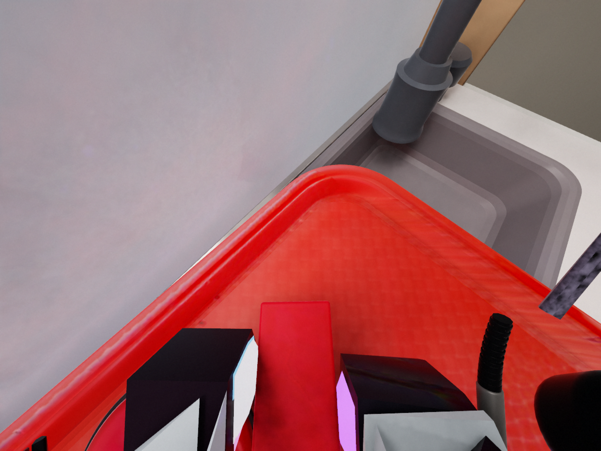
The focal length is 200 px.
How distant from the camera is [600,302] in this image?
15.4 centimetres

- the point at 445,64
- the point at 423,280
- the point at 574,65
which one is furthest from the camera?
the point at 574,65

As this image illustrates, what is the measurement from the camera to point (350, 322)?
0.421 ft

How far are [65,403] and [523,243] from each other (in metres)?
0.34

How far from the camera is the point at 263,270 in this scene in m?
0.14

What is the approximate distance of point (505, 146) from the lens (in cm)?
21.4

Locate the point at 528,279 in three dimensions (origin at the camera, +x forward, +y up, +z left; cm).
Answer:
(12.4, -3.3, -13.8)

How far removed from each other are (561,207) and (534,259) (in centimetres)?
6.3

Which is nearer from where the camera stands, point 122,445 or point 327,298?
point 122,445

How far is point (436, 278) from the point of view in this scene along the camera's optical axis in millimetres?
140

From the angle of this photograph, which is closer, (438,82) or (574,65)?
(438,82)

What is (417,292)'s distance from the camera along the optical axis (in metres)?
0.14

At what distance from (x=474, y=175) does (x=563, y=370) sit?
0.668ft

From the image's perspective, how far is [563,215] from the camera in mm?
178

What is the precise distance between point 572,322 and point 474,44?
28.3cm

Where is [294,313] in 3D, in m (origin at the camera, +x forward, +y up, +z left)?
(0.071, -0.030, 0.002)

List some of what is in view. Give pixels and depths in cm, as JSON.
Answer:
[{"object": "red block", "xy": [297, 413], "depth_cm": 6.0}]

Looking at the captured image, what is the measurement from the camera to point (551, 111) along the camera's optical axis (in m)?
1.14
